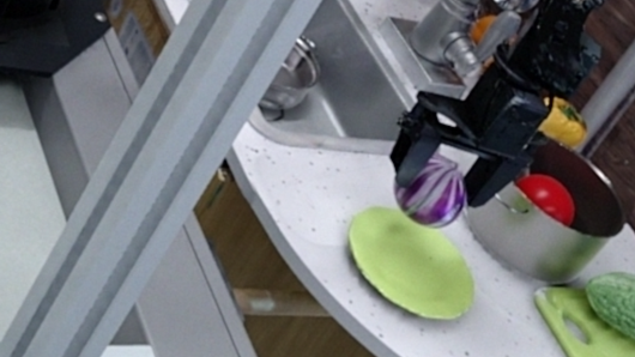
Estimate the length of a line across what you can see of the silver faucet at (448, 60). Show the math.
Real span ~ 7.6 cm
Edge pixels: (427, 12), (463, 92)
Apparent span = sqrt((463 - 427)**2 + (92 - 12)**2) = 88 px
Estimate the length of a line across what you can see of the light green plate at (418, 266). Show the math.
Real span ~ 9.6 cm
Edge pixels: (360, 212), (461, 313)
Apparent span = sqrt((461 - 360)**2 + (313 - 212)**2) = 143 px
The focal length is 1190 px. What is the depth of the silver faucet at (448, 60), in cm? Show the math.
Distance from the camera = focal length * real span / apparent span = 1190 * 7.6 / 88 = 102.8 cm
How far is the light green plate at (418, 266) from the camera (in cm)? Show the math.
Distance from the camera = focal length * real span / apparent span = 1190 * 9.6 / 143 = 79.9 cm
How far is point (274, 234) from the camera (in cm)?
77.0
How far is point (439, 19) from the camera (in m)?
1.012
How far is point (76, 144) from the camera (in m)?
0.685
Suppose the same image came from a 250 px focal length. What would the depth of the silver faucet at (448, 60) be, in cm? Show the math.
Distance from the camera = focal length * real span / apparent span = 250 * 7.6 / 88 = 21.6 cm
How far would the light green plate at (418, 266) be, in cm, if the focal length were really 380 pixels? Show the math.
Distance from the camera = focal length * real span / apparent span = 380 * 9.6 / 143 = 25.5 cm
